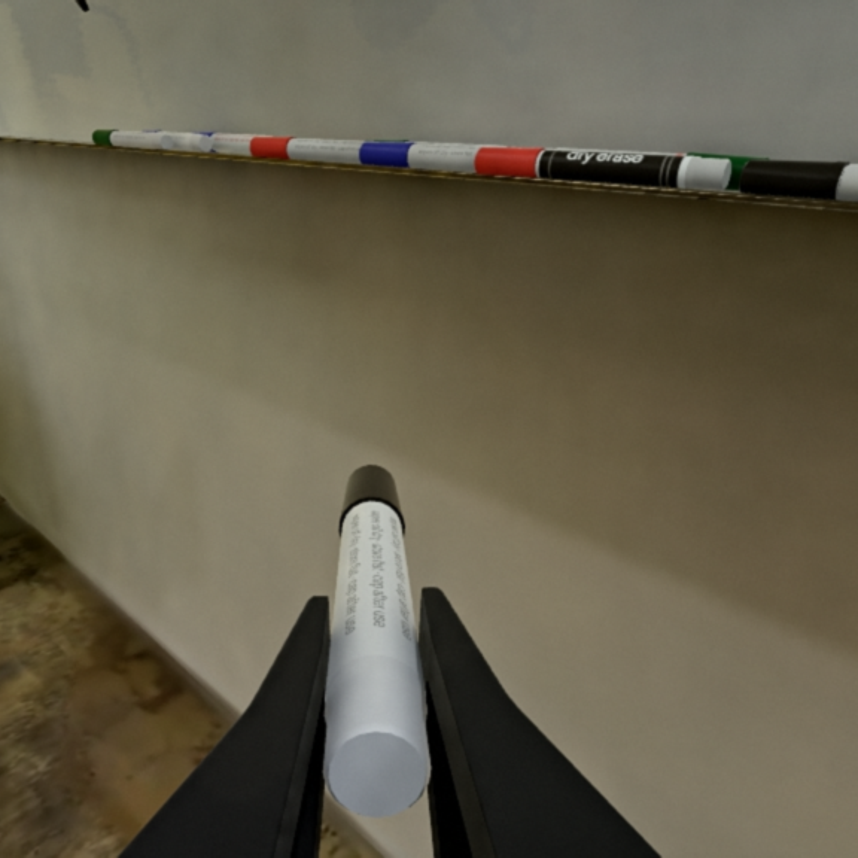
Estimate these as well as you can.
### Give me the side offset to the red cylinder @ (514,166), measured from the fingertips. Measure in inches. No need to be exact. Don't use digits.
right: three inches

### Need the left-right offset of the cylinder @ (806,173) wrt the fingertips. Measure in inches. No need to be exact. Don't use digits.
right: seven inches

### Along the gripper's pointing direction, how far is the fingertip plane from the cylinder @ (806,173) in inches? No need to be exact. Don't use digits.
nine inches

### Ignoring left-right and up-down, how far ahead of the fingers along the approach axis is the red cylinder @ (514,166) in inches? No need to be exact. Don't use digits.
thirteen inches

